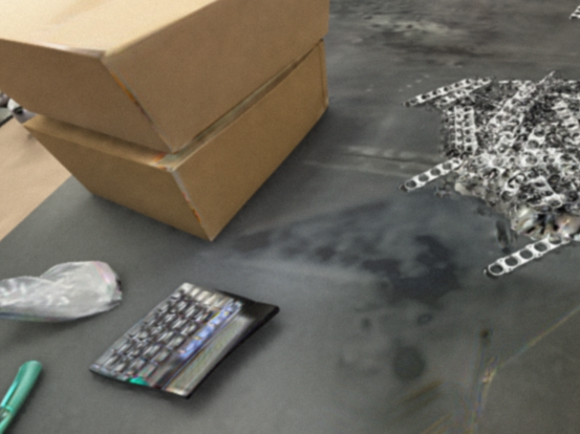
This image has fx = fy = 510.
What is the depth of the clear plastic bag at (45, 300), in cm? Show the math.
Real span ≈ 5.0 cm
Endpoints: (40, 276), (51, 321)
Span in the image = √((51 − 40)² + (321 − 276)²) = 46 px
Distance = focal length × real span ÷ span in the image = 510 × 5.0 ÷ 46 = 55.4 cm
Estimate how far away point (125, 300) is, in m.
0.58
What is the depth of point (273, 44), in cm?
63.7
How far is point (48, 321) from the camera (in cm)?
54.9
